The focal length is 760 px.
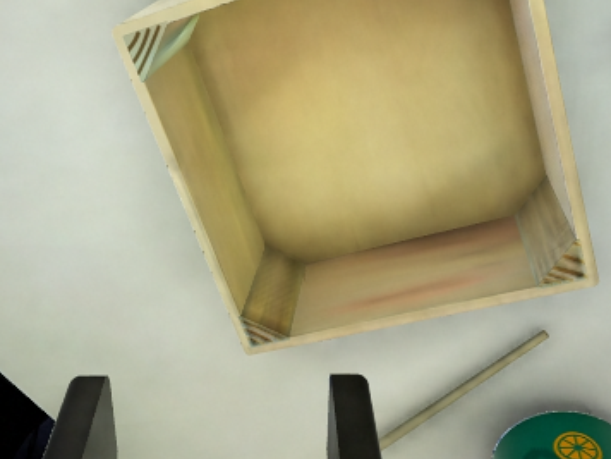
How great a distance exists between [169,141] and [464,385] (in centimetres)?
18.6

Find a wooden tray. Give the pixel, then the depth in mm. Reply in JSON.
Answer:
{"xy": [299, 140], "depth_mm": 314}

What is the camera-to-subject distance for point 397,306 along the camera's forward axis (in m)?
0.282

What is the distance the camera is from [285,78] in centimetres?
30.3

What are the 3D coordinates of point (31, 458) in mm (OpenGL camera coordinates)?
(-532, -443, -1451)

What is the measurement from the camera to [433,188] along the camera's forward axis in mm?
317

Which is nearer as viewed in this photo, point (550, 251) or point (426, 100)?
point (550, 251)

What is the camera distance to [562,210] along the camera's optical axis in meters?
0.278

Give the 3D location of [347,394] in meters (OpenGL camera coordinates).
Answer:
(0.007, -0.027, -0.123)

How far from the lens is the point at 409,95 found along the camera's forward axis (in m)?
0.301

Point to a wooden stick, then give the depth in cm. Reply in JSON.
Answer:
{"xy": [419, 420], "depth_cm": 36.7}

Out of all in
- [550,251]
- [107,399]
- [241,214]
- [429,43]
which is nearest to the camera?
[107,399]

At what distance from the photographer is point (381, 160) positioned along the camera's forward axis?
31.4cm

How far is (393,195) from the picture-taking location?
32.0 centimetres

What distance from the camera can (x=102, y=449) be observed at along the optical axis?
0.403 ft

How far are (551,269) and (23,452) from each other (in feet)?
4.658

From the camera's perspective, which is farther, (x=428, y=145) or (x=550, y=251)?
(x=428, y=145)

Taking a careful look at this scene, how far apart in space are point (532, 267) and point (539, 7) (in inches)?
3.71

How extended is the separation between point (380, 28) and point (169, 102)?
0.284 feet
